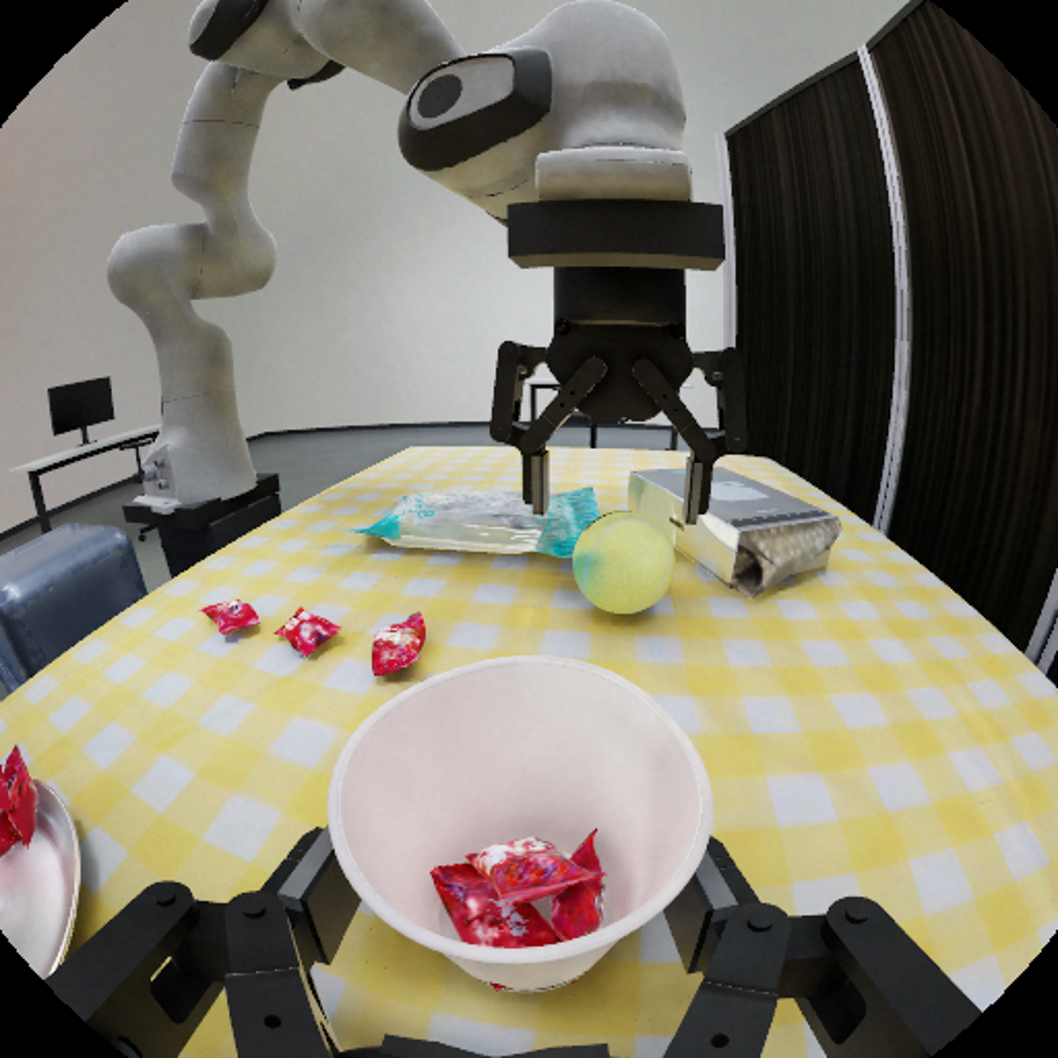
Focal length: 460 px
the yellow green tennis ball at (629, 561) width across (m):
0.063
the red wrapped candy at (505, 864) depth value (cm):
10.3
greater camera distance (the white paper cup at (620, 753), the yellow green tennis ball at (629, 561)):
yellow green tennis ball
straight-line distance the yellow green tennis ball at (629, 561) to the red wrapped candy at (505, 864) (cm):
18.2
